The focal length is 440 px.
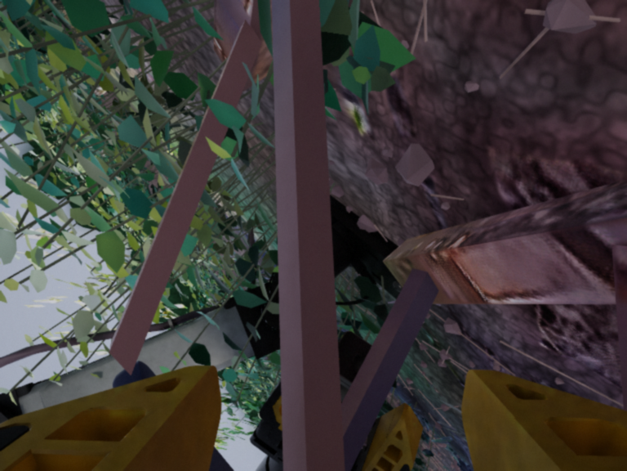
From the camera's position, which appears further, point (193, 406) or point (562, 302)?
point (562, 302)

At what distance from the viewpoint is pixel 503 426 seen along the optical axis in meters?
0.073

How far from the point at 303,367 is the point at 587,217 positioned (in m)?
0.138

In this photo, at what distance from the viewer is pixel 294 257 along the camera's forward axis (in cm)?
11.4

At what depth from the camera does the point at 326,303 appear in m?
0.114

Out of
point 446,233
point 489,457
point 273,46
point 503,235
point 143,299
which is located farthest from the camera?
point 446,233

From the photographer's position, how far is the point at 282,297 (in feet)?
0.399

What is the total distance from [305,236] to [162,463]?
0.203 ft

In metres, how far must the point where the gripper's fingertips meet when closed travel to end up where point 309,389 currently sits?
0.013

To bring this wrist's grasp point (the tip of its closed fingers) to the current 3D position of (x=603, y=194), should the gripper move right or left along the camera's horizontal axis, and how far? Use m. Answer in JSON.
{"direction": "right", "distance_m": 0.117}

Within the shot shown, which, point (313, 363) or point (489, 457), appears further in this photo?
point (313, 363)

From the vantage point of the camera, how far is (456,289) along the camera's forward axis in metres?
0.295

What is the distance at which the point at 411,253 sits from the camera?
32.5 cm

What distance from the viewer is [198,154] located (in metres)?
0.268

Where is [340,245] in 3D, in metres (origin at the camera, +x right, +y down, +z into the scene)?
(0.027, 0.010, 0.439)

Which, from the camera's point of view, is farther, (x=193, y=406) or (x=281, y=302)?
(x=281, y=302)

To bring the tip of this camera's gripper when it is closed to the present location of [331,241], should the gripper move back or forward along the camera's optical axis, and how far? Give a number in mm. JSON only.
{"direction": "forward", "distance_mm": 26}

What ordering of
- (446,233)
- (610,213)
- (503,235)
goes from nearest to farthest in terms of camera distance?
(610,213)
(503,235)
(446,233)

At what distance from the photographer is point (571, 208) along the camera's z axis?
19.3 centimetres

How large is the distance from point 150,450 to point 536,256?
0.194 meters

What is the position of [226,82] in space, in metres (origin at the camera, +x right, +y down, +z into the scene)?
(-0.056, -0.097, 0.279)

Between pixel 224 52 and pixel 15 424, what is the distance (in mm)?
339

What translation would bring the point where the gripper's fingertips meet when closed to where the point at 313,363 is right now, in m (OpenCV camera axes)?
(-0.005, -0.001, 0.013)

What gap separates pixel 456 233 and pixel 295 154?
198mm

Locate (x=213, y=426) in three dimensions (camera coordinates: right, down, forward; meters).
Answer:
(-0.021, 0.041, 0.093)

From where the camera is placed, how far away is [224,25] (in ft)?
1.050
